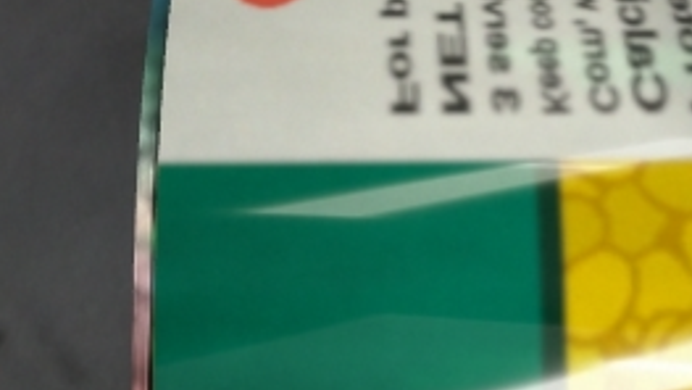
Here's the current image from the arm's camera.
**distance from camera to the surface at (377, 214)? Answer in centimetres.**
Approx. 10.4 centimetres

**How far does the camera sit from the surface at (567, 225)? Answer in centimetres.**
Approx. 10.4 centimetres

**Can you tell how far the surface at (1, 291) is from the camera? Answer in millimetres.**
Approx. 166 millimetres

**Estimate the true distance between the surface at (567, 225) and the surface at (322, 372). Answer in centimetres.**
Approx. 1.7 centimetres

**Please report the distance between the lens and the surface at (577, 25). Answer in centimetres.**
Approx. 11.3 centimetres

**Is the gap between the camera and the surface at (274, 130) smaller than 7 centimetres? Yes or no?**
No

